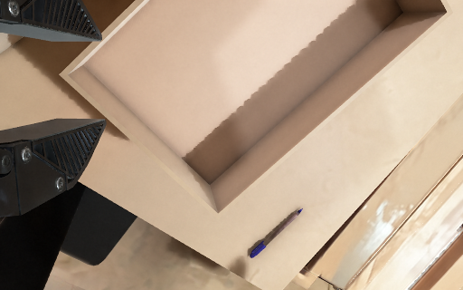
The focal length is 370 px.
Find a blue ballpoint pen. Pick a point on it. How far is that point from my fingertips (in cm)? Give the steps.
Where the fingertips would meet: pixel (80, 80), depth ≈ 19.0 cm
Blue ballpoint pen: pixel (251, 256), depth ≈ 67.9 cm
Forward = object depth − fingertip depth = 67.9 − 19.0 = 48.9 cm
Right of the fingertips ≈ 11.5 cm
Down from the fingertips ≈ 23.7 cm
Distance = √(forward² + right² + down²) = √(48.9² + 11.5² + 23.7²) = 55.5 cm
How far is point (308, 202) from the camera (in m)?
0.676
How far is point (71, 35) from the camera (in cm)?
15.9
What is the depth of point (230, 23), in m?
0.445
